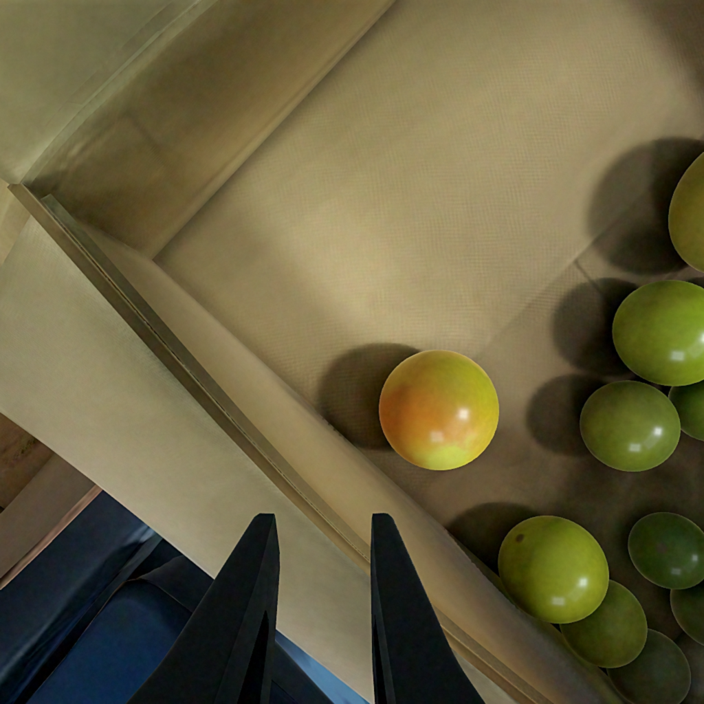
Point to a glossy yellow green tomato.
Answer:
(561,591)

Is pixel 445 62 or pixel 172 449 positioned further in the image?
pixel 445 62

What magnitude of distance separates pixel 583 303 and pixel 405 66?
0.427 ft

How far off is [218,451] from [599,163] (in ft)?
0.685

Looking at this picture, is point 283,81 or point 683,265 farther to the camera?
point 683,265

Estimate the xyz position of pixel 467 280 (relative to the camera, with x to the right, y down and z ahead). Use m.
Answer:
(0.051, -0.032, 0.245)

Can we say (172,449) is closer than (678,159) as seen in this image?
Yes

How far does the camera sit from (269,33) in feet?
0.483

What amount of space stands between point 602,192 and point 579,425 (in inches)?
4.17

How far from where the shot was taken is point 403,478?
252 millimetres

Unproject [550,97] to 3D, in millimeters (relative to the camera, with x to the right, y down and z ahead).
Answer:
(86, -111, 240)

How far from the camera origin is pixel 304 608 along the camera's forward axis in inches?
8.17

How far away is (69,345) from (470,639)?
13.6cm

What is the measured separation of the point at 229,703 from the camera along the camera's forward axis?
0.212 feet

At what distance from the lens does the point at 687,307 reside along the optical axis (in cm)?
21.4

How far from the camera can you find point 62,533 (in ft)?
1.528

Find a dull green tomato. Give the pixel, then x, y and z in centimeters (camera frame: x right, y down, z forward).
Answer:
[656,550], at (13.2, 8.6, 23.7)

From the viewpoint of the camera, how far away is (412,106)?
0.235 meters

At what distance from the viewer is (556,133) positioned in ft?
0.792
